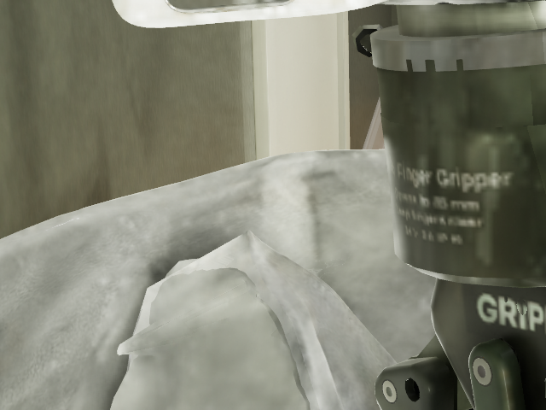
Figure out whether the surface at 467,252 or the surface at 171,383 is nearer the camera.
The surface at 467,252 is the nearer one.
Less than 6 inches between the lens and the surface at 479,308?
no
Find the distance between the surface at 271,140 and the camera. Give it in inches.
Looks like 82 inches.
